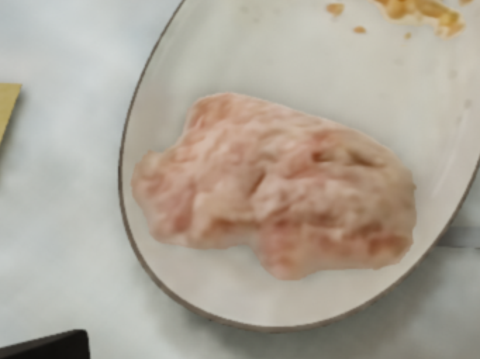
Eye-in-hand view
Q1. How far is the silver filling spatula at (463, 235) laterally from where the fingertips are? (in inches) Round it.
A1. right by 3 in

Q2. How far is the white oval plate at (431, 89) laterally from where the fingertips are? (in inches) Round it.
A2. right by 3 in

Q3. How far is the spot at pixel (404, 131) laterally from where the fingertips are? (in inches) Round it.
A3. right by 2 in

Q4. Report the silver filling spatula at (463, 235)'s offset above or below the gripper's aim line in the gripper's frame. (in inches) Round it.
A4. down by 2 in

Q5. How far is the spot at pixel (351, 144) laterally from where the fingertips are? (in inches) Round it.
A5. right by 1 in

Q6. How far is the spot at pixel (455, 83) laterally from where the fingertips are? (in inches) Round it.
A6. right by 4 in

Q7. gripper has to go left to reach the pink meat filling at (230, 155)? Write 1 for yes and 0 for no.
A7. 1

